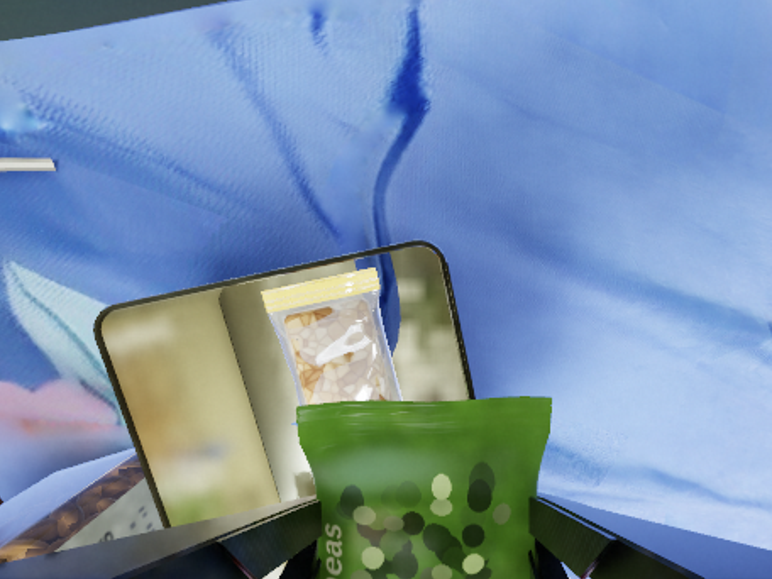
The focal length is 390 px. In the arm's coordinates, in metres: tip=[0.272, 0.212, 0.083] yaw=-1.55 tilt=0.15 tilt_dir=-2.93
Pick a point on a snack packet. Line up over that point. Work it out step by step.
Snack packet: at (329, 369)
Where the gripper would land: (429, 381)
Error right in the picture ~ -0.053 m
Error up in the picture ~ 0.013 m
Picture right, in the arm's axes = (cos(yaw), sin(yaw)) = (cos(-1.55), sin(-1.55)) = (0.021, -1.000)
Picture up, in the arm's axes = (-sin(yaw), cos(yaw)) = (1.000, 0.021)
Move = error right * picture right + error up * picture up = -0.053 * (0.021, -1.000) + 0.013 * (1.000, 0.021) = (0.012, 0.053) m
Target = tip + move = (0.272, 0.212) + (0.012, 0.053) = (0.284, 0.265) m
Length of the move = sqrt(0.012**2 + 0.053**2) = 0.054 m
Already lined up (within 0.02 m)? 0.054 >= 0.02, so no
